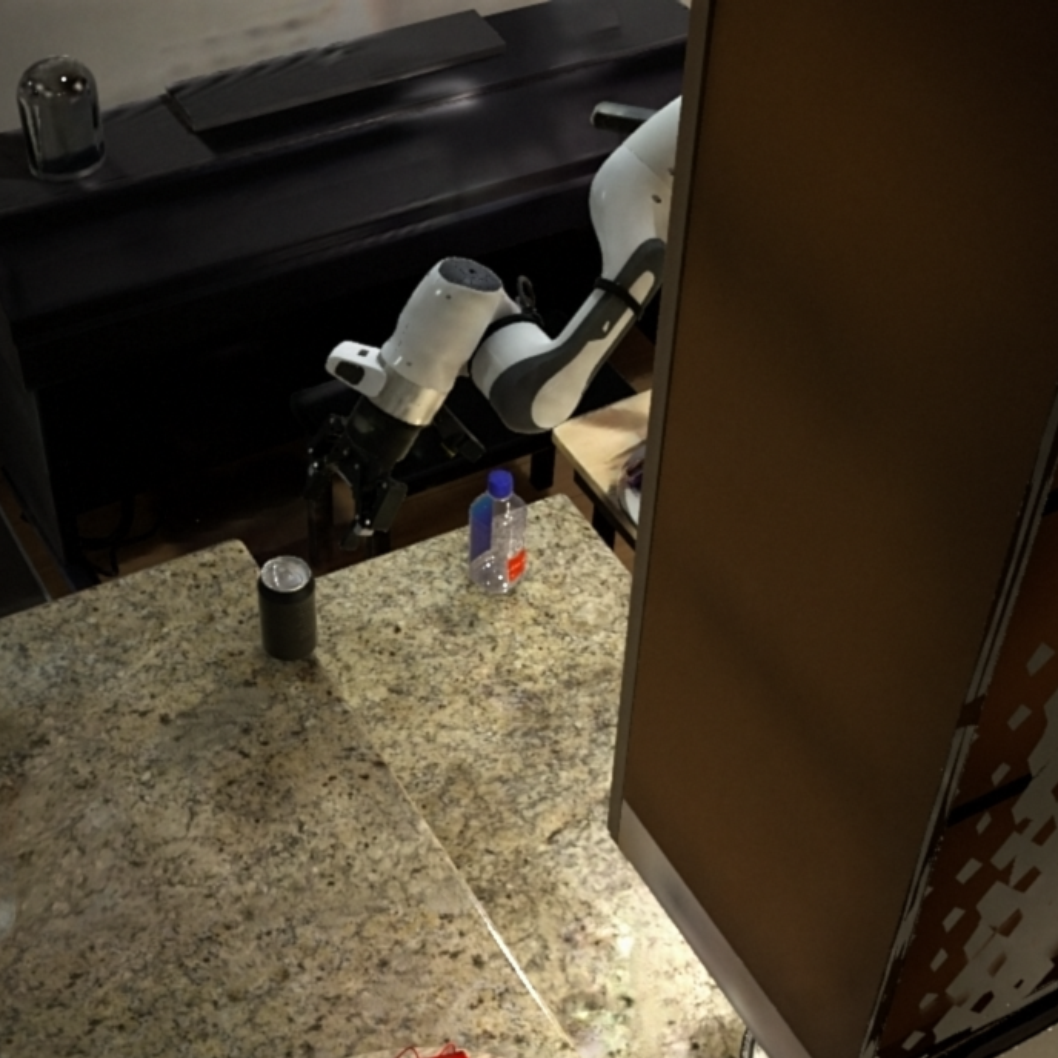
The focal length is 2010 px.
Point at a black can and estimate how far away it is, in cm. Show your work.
Position in the image: (292, 606)
Opposite edges: (285, 556), (290, 661)
Span in the image = sqrt((290 - 285)^2 + (661 - 556)^2) = 105 px
Real span: about 12.6 cm
Depth = focal length * real span / span in the image = 2010 * 12.6 / 105 = 241.2 cm
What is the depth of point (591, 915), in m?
2.302
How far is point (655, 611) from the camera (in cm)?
142.4
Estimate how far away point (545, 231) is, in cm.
368.4
